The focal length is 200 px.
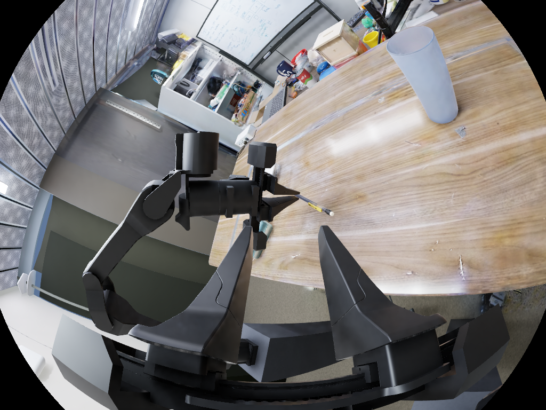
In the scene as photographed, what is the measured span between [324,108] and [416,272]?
54.8 centimetres

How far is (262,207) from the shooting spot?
336mm

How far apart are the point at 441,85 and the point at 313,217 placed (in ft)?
1.266

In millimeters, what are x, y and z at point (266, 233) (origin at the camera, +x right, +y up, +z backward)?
(-19, -82, -574)

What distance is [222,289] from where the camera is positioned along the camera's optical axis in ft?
0.239

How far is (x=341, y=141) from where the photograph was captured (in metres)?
0.479

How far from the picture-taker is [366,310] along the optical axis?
2.42 inches

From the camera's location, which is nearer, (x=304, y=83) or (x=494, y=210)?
(x=494, y=210)

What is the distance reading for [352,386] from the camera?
1.92 inches

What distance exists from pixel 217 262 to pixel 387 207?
0.703 m

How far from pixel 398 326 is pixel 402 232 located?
0.294m

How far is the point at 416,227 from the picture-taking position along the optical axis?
26.6 cm

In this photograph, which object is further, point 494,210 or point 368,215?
point 368,215

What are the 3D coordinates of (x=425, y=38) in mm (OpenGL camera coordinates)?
(241, 263, -173)

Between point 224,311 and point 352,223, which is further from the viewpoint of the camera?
point 352,223

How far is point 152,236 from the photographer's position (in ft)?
5.446

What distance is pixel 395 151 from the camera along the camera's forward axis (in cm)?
33.9

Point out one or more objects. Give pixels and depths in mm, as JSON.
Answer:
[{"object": "wooden box", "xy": [336, 44], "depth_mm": 569}, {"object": "tall bluish cup", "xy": [416, 49], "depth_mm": 207}, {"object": "white power box", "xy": [250, 132], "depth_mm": 999}]
